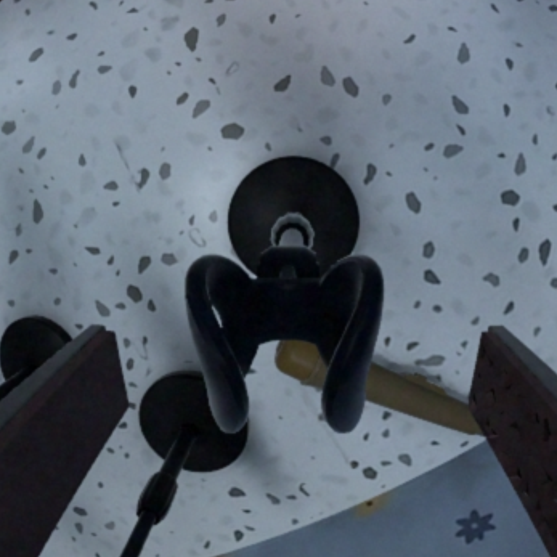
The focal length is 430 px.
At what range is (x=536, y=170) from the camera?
1.136 ft

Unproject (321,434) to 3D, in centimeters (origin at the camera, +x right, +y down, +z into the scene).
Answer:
(4.2, 15.6, 40.6)

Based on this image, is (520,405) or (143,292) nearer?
(520,405)

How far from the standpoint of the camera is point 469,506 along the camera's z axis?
1.091 ft

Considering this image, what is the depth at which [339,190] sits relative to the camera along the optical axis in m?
0.349

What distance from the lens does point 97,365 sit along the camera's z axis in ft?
0.253

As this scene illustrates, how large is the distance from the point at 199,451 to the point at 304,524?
153 millimetres

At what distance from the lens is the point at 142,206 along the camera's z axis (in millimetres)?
379

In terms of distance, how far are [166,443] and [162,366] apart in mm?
80

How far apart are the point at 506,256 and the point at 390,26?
24.0 centimetres

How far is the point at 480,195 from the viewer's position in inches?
13.99

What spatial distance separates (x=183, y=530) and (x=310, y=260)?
0.465 metres

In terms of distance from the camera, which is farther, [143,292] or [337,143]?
[143,292]

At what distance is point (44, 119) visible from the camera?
14.57 inches

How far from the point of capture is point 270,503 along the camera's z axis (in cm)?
42.6

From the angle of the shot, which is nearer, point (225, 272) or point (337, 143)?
point (225, 272)

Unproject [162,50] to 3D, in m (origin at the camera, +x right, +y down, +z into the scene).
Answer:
(-0.111, -0.212, 0.352)

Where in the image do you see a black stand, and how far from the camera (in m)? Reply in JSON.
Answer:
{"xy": [289, 225], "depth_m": 0.223}
